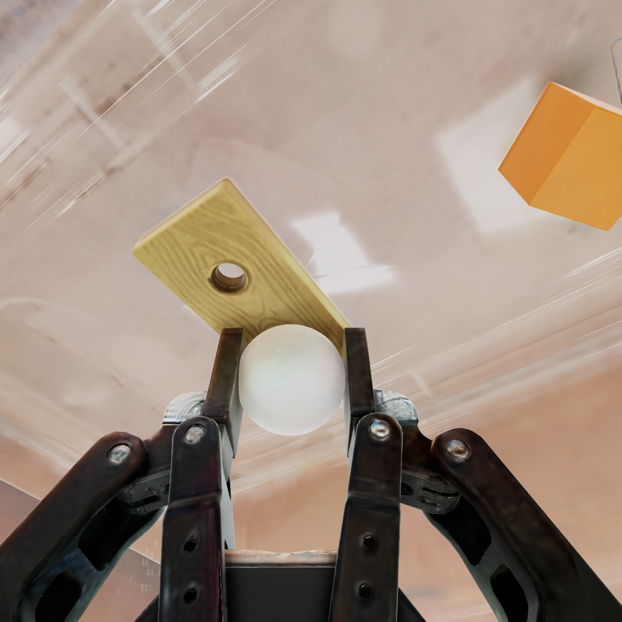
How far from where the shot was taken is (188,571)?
0.08 m

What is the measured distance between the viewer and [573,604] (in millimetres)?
82

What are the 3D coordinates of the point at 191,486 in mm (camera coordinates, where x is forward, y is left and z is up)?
(100, 27, -40)

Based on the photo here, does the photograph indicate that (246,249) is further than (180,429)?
Yes

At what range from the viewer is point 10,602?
82mm

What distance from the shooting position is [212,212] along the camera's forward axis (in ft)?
0.42

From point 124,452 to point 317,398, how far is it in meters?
0.05

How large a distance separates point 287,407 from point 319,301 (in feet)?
0.13

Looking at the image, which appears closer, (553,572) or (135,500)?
(553,572)

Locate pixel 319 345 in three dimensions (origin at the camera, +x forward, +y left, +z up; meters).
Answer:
(0.135, -0.003, -0.011)

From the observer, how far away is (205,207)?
0.420 feet

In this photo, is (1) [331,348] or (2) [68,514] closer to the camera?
(2) [68,514]

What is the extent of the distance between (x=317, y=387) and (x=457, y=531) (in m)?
0.05

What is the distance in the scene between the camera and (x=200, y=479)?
0.10 m

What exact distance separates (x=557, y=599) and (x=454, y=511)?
0.04 meters

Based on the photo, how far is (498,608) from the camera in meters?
0.10

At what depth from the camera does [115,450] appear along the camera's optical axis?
0.355ft
